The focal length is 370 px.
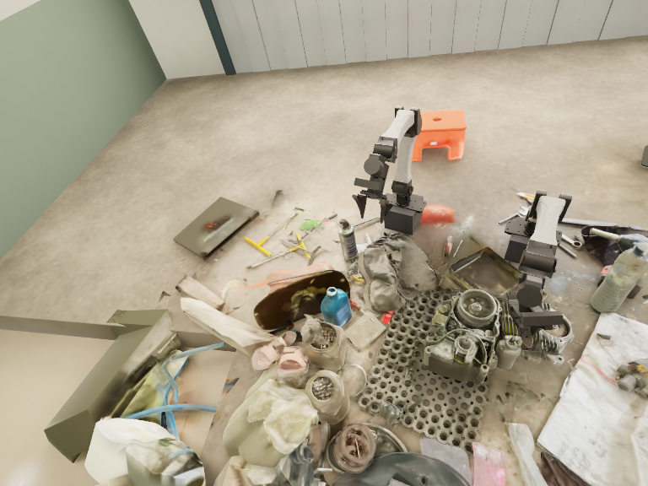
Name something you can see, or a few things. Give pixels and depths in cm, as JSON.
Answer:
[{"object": "dark grey rectangular slab", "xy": [224, 225], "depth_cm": 194.8}, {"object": "translucent whitish strip", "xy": [522, 433], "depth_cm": 112.4}, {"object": "grey engine block", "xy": [456, 339], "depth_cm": 111.5}, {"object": "cloudy plastic jar", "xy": [331, 415], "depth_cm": 117.3}, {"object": "grey perforated mat", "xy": [393, 341], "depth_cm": 139.8}, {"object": "dark brown oval panel", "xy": [287, 294], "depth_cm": 140.9}]

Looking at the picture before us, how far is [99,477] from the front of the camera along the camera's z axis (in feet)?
4.05

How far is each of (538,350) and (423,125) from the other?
129.7 cm

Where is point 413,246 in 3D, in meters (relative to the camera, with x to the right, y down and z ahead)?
(0.399, 0.017, 1.633)

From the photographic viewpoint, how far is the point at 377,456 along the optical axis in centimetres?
114.3

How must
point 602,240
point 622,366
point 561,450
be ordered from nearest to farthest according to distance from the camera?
point 561,450 → point 622,366 → point 602,240

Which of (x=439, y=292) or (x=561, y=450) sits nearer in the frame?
(x=561, y=450)

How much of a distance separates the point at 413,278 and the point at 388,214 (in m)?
0.35

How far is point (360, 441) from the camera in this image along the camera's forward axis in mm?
1149

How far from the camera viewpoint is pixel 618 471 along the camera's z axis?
3.371 feet

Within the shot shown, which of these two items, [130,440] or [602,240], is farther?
[602,240]

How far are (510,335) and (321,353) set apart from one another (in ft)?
1.97

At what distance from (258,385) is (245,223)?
92.6 centimetres

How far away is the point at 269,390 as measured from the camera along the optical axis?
1163 mm

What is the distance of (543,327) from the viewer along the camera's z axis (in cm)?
98.4

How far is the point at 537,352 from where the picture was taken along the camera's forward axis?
1.13 meters

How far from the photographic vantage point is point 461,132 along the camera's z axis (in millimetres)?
1937

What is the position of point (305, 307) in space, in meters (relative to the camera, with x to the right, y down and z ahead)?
(-0.076, 0.258, 1.471)
